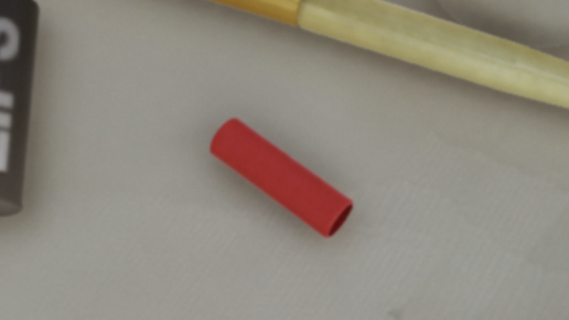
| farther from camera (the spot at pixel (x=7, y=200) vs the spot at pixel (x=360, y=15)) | The spot at pixel (x=360, y=15) |
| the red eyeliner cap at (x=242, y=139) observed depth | 6 inches |
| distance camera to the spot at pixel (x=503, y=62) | 6 inches |
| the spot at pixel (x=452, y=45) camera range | 6 inches |
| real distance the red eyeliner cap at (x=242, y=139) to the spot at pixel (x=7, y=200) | 2 inches |
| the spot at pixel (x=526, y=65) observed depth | 6 inches |
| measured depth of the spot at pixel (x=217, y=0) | 7 inches |
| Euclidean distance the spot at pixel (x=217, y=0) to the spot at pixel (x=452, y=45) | 2 inches |
